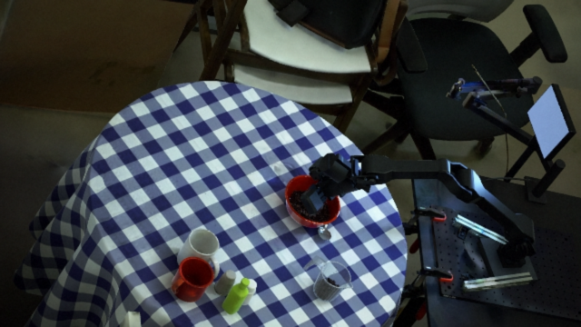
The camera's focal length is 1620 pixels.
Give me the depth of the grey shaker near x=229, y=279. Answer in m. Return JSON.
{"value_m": 4.12}
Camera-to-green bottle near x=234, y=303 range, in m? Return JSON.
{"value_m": 4.10}
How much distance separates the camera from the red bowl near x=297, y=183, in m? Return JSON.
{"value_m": 4.45}
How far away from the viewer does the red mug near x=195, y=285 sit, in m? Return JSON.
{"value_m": 4.05}
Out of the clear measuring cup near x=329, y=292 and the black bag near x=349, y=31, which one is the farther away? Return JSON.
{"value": "black bag"}
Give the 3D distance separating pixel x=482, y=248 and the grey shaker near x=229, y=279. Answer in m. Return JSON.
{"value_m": 0.81}
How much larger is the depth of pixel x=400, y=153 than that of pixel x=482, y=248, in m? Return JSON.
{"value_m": 1.26}
